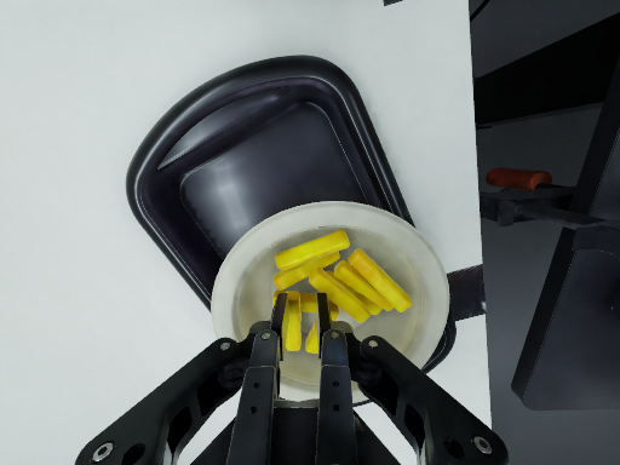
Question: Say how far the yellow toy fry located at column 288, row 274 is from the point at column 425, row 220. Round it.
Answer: 11 centimeters

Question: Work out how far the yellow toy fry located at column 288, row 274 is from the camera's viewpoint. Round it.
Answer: 17 centimeters

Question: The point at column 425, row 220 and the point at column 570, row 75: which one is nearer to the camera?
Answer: the point at column 425, row 220

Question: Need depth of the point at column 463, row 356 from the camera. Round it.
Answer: 22 centimeters

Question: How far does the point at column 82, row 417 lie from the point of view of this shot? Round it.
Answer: 24 centimeters

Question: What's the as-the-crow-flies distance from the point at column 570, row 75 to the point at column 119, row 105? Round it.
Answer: 42 centimeters

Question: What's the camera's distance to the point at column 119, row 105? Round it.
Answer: 15 centimeters

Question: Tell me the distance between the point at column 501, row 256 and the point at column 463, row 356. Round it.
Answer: 109 centimeters

